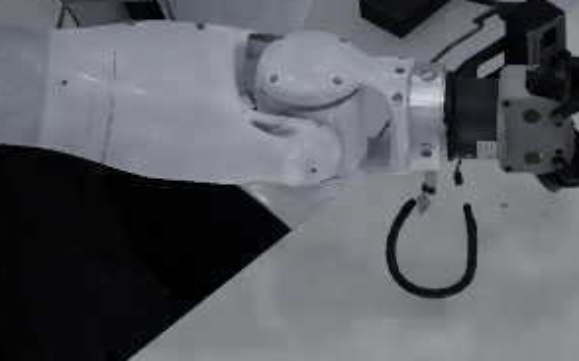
<question>Tell me the distance from the viewpoint to the spot at pixel (419, 93).</question>
<answer>2.82 m.</answer>
<question>Now find how far the spot at pixel (419, 93) is from the spot at pixel (432, 248).</question>
<answer>0.24 m.</answer>
<question>Is the spot at pixel (234, 179) nearer than 5 m to the camera or not? Write 1 for yes and 0 for no.</question>
<answer>1</answer>
<question>How far from the camera would you say the spot at pixel (485, 360) is?</question>
<answer>2.95 m.</answer>
<question>What's farther from the viewpoint: the spot at pixel (432, 248) or the spot at pixel (93, 210)?</question>
<answer>The spot at pixel (93, 210).</answer>
<question>How much distance separates the camera from the spot at pixel (328, 238)?</question>
<answer>3.05 m.</answer>
<question>Find the distance between the spot at pixel (16, 40) and the camera.</question>
<answer>2.81 m.</answer>
